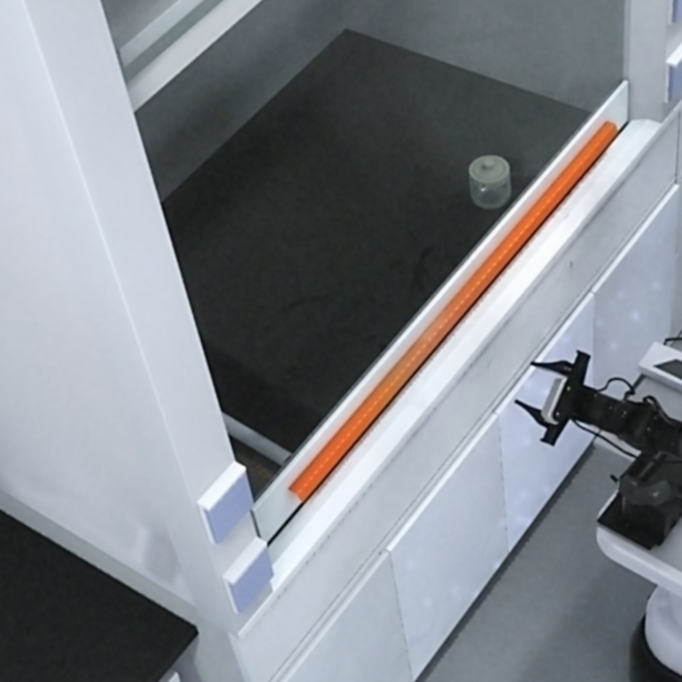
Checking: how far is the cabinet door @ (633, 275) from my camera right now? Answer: Approximately 3.27 metres.
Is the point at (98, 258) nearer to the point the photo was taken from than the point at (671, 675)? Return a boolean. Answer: True
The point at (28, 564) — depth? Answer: About 2.63 metres.
